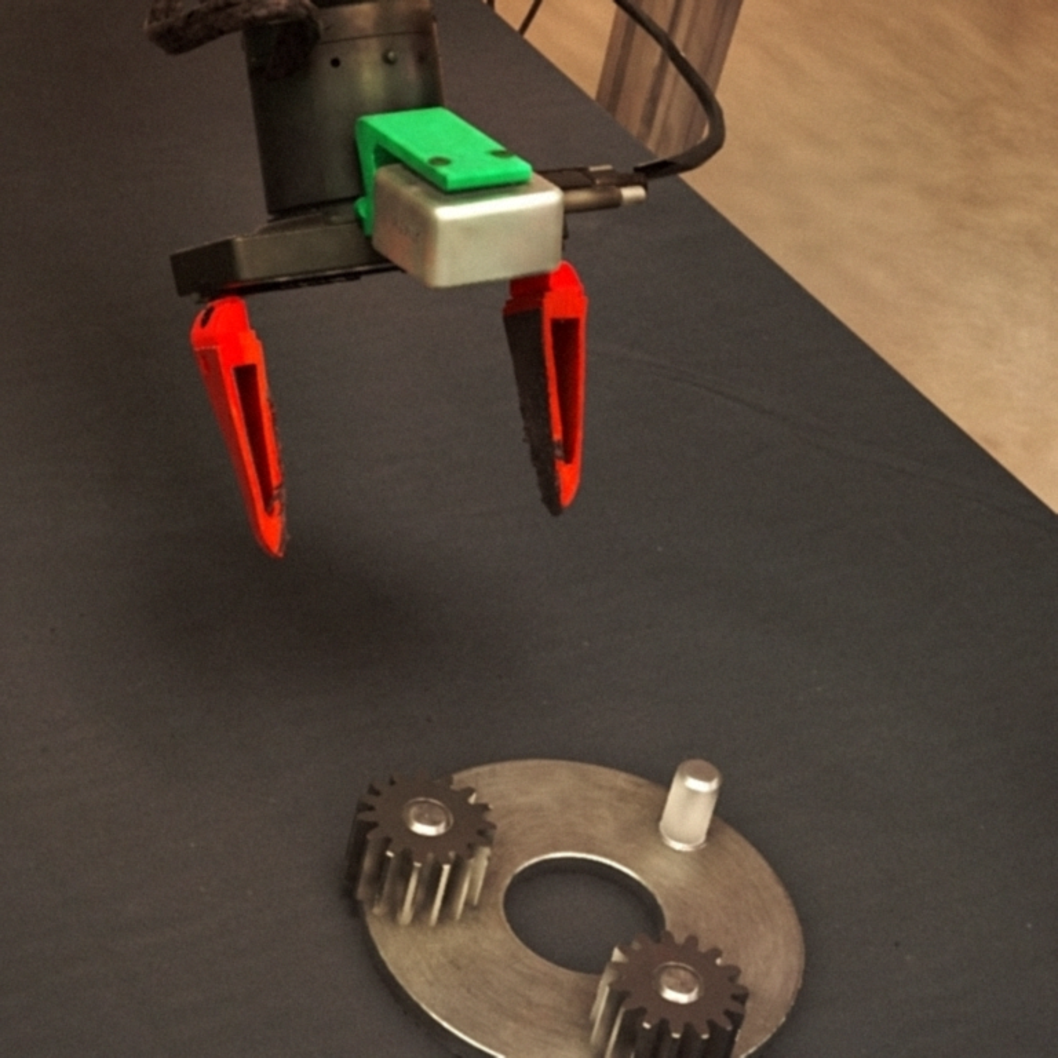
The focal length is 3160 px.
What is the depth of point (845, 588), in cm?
113.0
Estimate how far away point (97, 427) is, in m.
1.118
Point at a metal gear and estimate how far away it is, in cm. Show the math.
Position in the image: (692, 1025)
Endpoints: (597, 993), (749, 993)
Span in the image = 749 − 597 = 152 px
Physical span ≈ 4.4 cm
Depth = focal length × physical span / span in the image = 3160 × 4.4 / 152 = 91.5 cm
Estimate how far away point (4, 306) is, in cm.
116.5
